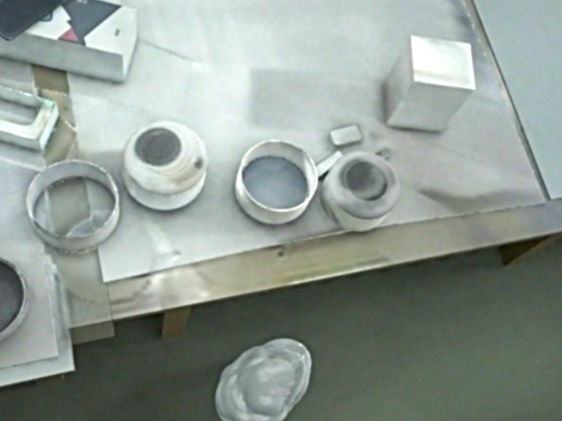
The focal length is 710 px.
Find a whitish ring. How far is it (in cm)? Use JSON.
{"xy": [53, 239], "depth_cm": 117.9}
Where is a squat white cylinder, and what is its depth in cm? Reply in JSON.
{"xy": [164, 160], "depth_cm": 121.6}
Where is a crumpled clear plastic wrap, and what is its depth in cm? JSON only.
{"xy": [245, 384], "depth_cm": 140.0}
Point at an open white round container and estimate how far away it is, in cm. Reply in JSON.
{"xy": [289, 187], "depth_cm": 138.3}
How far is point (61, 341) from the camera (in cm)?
116.1
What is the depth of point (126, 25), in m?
1.312
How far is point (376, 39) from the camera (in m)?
1.597
